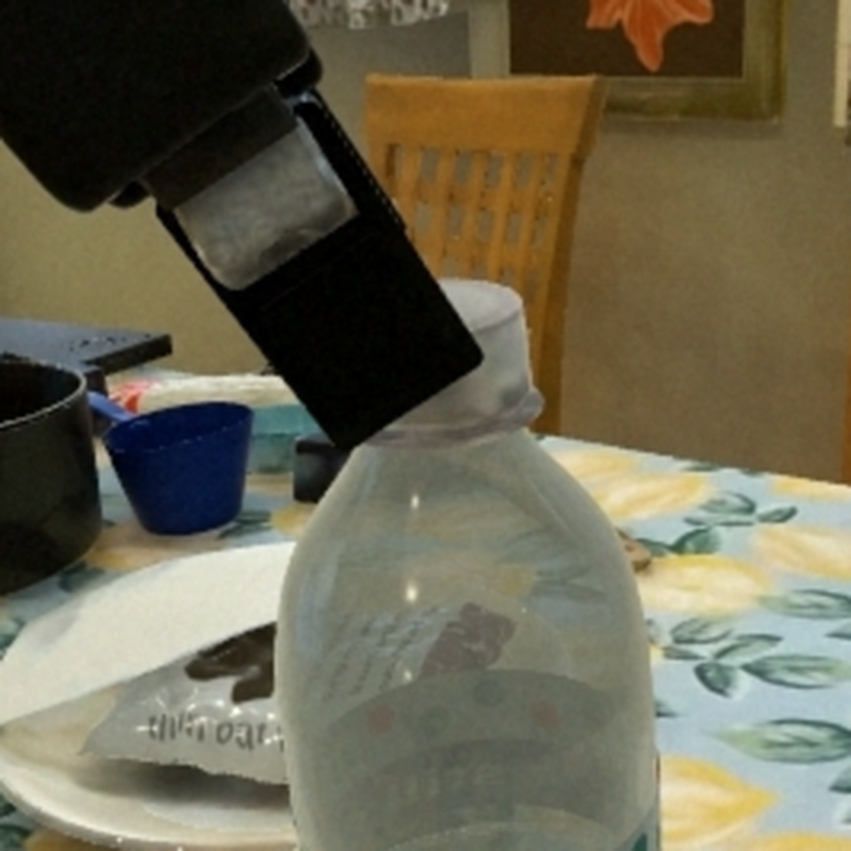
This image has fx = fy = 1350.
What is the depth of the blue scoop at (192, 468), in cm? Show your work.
Real size ≈ 7.1 cm
Edge pixels: (111, 462), (245, 473)
Size in pixels = √((245 - 111)² + (473 - 462)²) = 134 px
Distance from the camera = focal length · real size / size in pixels = 1350 · 7.1 / 134 = 71.5 cm
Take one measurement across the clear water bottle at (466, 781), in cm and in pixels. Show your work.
Real size ≈ 6.2 cm
Edge pixels: (290, 799), (659, 762)
Size in pixels = √((659 - 290)² + (799 - 762)²) = 371 px
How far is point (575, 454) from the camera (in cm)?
87.6
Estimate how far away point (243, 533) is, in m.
0.750
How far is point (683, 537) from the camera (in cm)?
73.1
